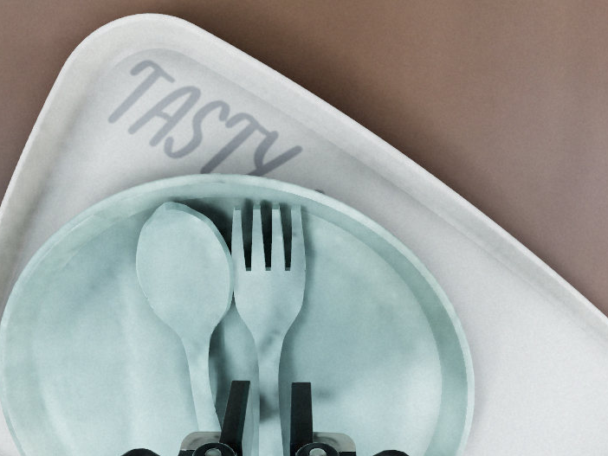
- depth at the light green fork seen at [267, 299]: 17.3 cm
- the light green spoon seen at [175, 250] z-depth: 16.5 cm
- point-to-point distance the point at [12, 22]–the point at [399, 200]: 15.8 cm
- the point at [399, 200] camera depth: 17.1 cm
